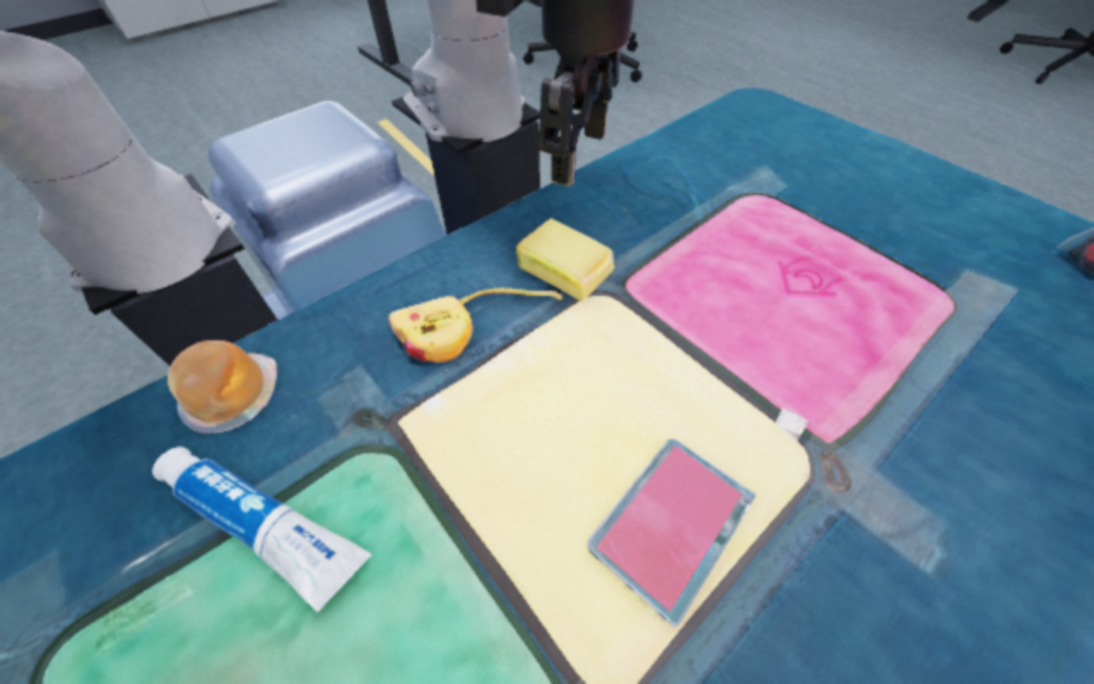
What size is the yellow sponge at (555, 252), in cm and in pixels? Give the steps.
True span: about 10.6 cm
Edges: (526, 236), (604, 279)
Span in the image = sqrt((604 - 526)^2 + (279 - 236)^2) = 89 px
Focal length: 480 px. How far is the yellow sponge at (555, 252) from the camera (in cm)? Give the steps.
Distance from the camera = focal length * true span / span in the image = 480 * 10.6 / 89 = 57.2 cm
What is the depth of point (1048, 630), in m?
0.359
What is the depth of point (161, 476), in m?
0.404
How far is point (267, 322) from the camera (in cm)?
69.4
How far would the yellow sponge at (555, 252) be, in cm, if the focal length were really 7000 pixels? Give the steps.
Distance from the camera = focal length * true span / span in the image = 7000 * 10.6 / 89 = 833.7 cm
